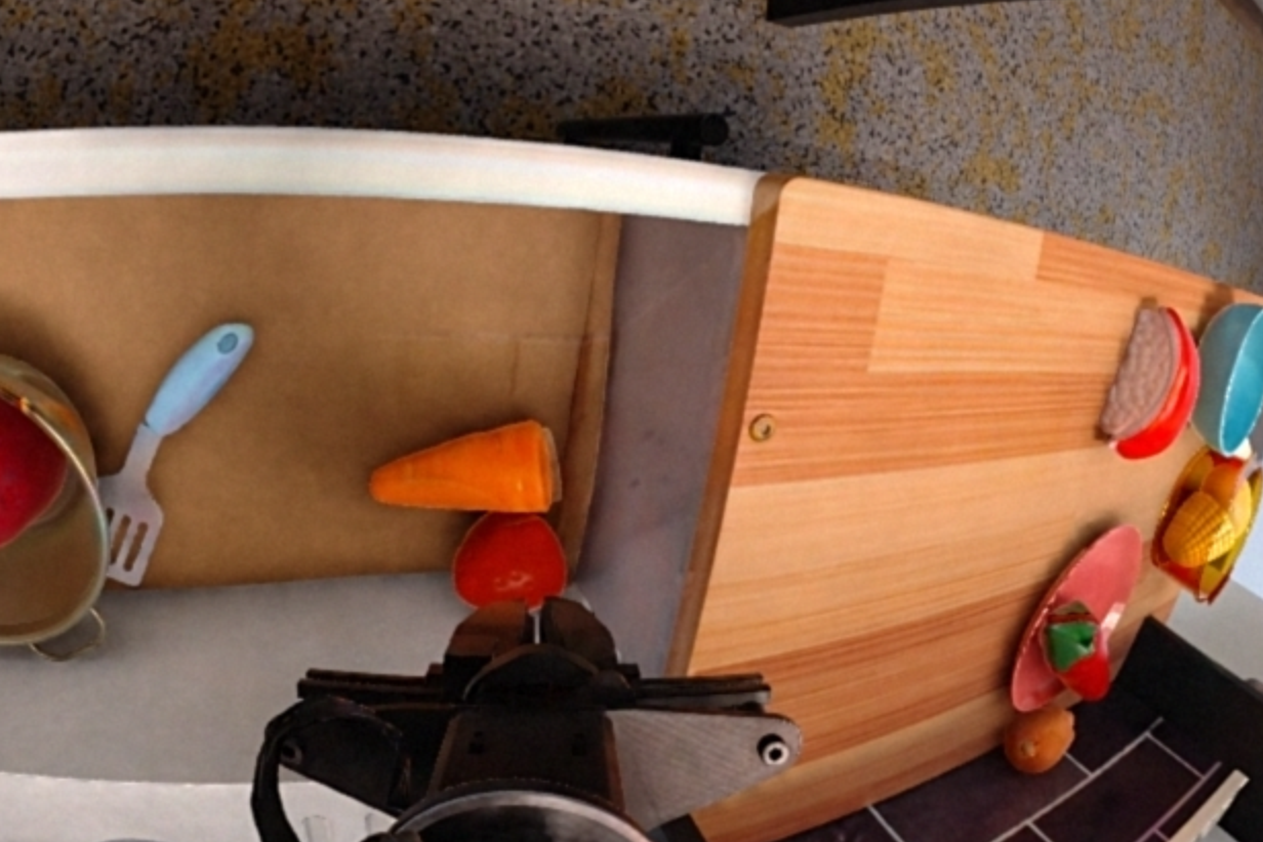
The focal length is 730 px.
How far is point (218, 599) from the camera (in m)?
0.236
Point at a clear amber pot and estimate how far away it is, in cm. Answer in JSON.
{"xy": [1190, 541], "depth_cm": 26.1}
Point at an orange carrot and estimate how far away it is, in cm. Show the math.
Location: (513, 480)
Edges: (383, 466), (559, 466)
Size in pixels = 559 - 383 = 176 px
Physical size ≈ 5.9 cm
Distance from the camera = focal length · physical size / size in pixels = 730 · 5.9 / 176 = 24.5 cm
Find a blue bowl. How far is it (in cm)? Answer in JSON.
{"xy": [1241, 390], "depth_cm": 25.9}
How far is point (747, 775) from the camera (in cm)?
12.0
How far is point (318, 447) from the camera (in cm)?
23.2
